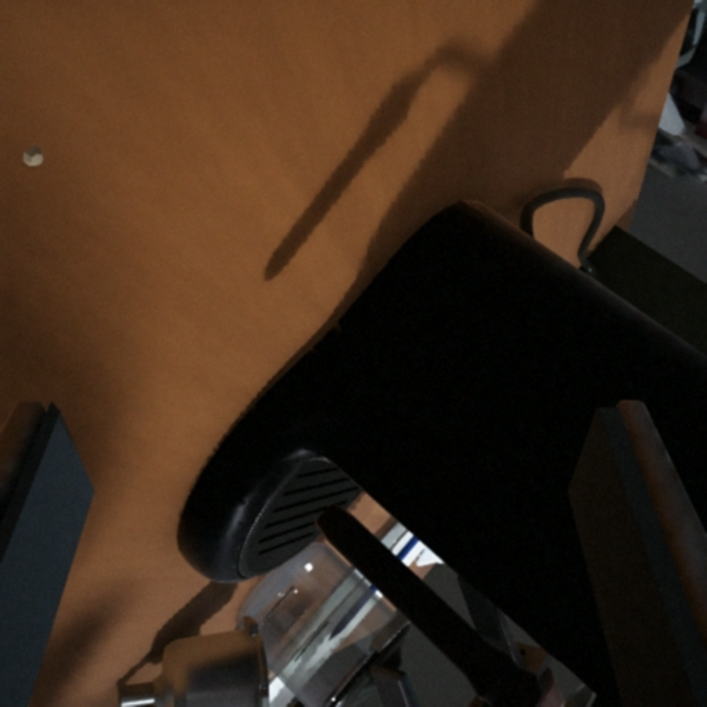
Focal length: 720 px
Input: Which has the larger distance to the camera, the power cord at (524, 216) or the spot at pixel (468, 551)?
Output: power cord at (524, 216)
Input: Tell me how far into the scene the spot at pixel (72, 524) sits, measured from the camera. Answer in centimetres. Round it.
Output: 11
Input: Does the camera see the spot at pixel (417, 460) from a shorter distance than the spot at pixel (50, 495)? (yes/no)
Output: no
Input: What's the z-distance of the spot at pixel (566, 372) from the camera, in centimetres? Round it.
Output: 28
Input: Can you tell how far the spot at pixel (695, 557) is from the camera, in centimetres? Round it.
Output: 9
Input: distance from camera to the spot at pixel (449, 406), in centimetres? Round it.
Output: 28
Input: Tell me how far it is between the power cord at (524, 216) and the spot at pixel (449, 406). Answer in centimetres. Round it.
Output: 14
